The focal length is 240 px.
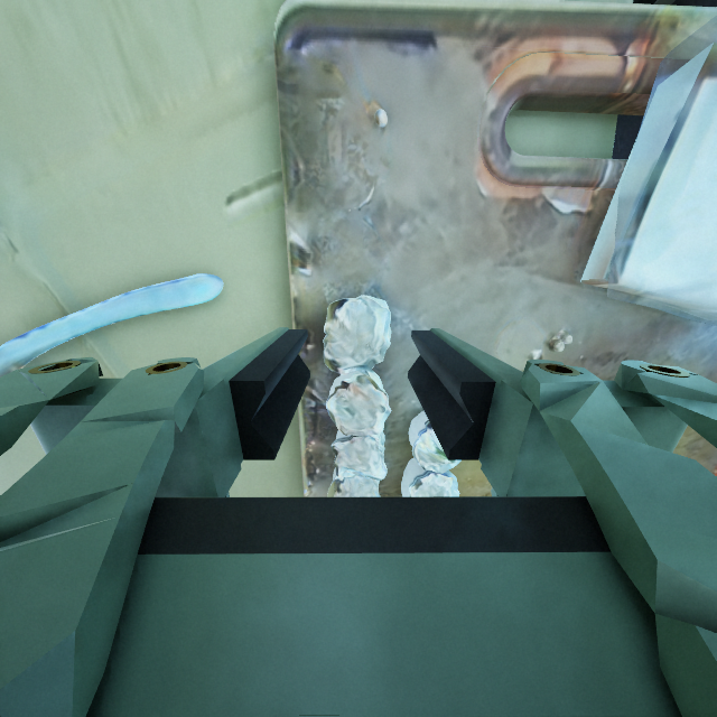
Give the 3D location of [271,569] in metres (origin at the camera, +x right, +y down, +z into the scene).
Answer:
(-0.006, 0.016, 0.018)

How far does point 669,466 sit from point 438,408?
5.0 cm

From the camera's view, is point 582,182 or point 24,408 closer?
point 24,408

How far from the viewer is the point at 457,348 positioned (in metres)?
0.073

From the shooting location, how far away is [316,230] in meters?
0.120

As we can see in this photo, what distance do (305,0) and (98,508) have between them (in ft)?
0.560

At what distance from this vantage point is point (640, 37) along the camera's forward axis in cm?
10.0

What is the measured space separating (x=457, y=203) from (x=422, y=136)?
0.108ft

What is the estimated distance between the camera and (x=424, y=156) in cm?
11.2

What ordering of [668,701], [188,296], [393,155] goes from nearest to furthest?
[668,701] → [393,155] → [188,296]

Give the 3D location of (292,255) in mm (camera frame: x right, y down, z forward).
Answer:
(-33, -52, 123)

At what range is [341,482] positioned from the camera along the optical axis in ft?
0.472

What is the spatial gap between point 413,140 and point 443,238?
0.044 metres

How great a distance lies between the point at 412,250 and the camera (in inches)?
4.88

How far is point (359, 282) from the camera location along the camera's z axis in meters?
0.128

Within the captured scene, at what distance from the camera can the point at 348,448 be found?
0.137m

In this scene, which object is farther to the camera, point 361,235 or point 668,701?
point 361,235
